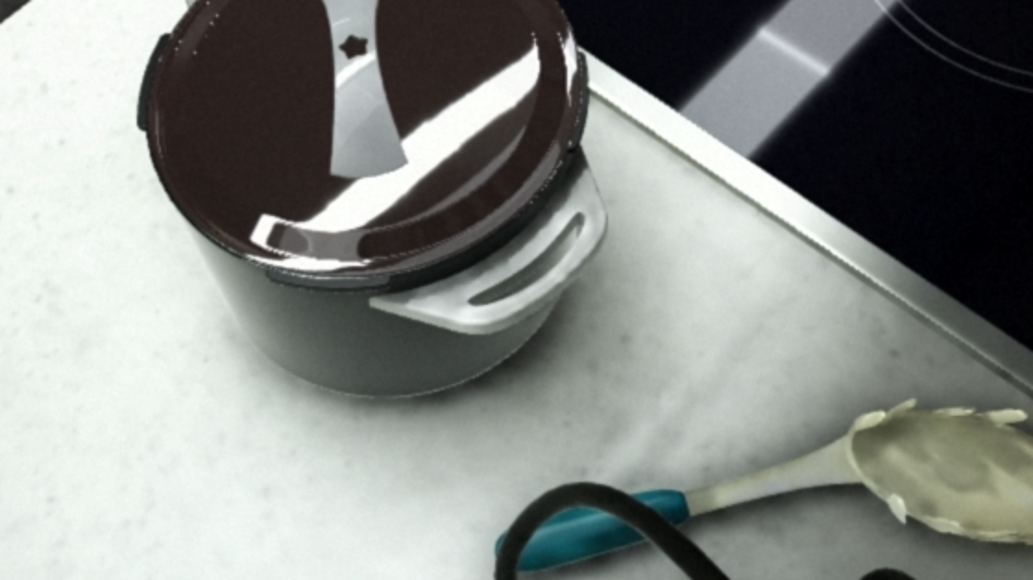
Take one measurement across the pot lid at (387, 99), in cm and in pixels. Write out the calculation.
True size ~ 11.2 cm
Endpoints: (150, 99), (582, 99)
Apparent size = 582 - 150 = 432 px
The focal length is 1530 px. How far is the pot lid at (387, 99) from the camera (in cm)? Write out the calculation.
Distance from the camera = focal length * true size / apparent size = 1530 * 11.2 / 432 = 39.7 cm
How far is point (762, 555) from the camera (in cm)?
40.5
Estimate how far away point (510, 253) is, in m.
0.38
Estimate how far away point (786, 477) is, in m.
0.41
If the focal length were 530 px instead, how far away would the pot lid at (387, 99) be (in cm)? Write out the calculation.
Distance from the camera = focal length * true size / apparent size = 530 * 11.2 / 432 = 13.7 cm
